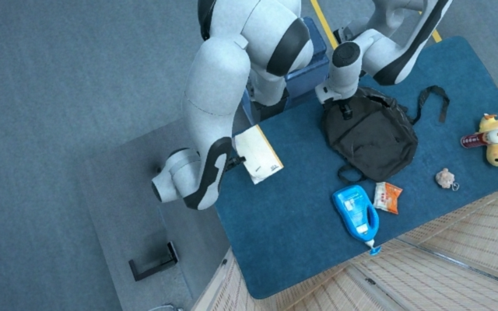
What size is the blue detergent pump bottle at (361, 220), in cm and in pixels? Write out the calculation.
Actual span ≈ 23.4 cm
Edges: (344, 187), (371, 239)
Span in pixels = √((371 - 344)² + (239 - 187)²) = 59 px
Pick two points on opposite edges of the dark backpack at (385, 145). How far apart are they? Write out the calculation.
Actual span ≈ 37.3 cm
Edges: (385, 94), (385, 180)
Span in pixels = 180 - 94 = 86 px
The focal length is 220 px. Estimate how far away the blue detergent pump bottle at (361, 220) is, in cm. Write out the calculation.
Distance from the camera = focal length · actual span / span in pixels = 220 · 23.4 / 59 = 87.3 cm
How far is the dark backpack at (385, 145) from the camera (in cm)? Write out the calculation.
Distance from the camera = focal length · actual span / span in pixels = 220 · 37.3 / 86 = 95.4 cm
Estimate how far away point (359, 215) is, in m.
0.908
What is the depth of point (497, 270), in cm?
78.6
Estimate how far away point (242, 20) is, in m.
0.365
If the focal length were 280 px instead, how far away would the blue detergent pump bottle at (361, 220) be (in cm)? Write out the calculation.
Distance from the camera = focal length · actual span / span in pixels = 280 · 23.4 / 59 = 111.1 cm
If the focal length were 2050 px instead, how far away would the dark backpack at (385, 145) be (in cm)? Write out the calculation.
Distance from the camera = focal length · actual span / span in pixels = 2050 · 37.3 / 86 = 889.1 cm
